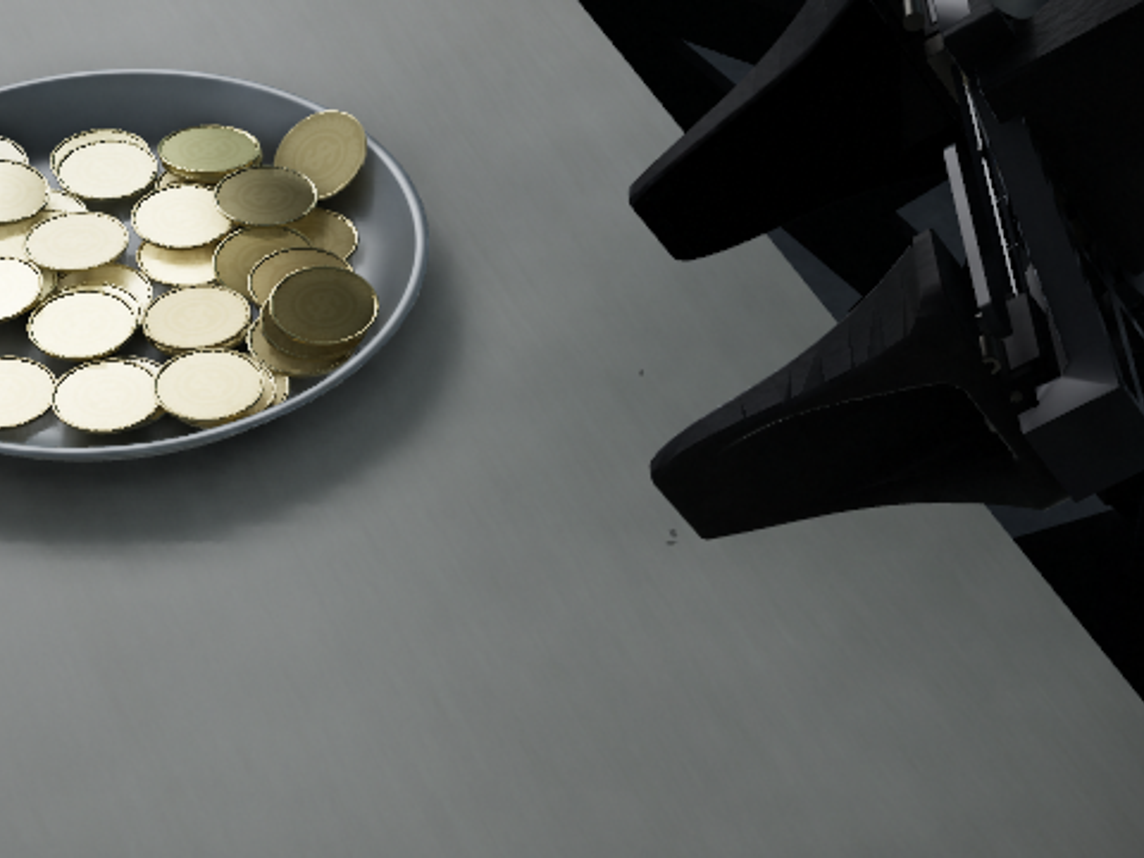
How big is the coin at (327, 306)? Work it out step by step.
Physical size ≈ 3.4 cm
Edge pixels: (269, 306), (378, 306)
Apparent size = 378 - 269 = 109 px
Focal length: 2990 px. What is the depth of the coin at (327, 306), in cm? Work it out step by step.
Distance = focal length × physical size / apparent size = 2990 × 3.4 / 109 = 93.3 cm
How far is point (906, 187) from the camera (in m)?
1.202
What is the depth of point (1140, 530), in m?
1.178
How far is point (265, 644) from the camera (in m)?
0.828
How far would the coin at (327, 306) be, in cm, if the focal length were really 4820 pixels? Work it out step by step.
Distance = focal length × physical size / apparent size = 4820 × 3.4 / 109 = 150.3 cm
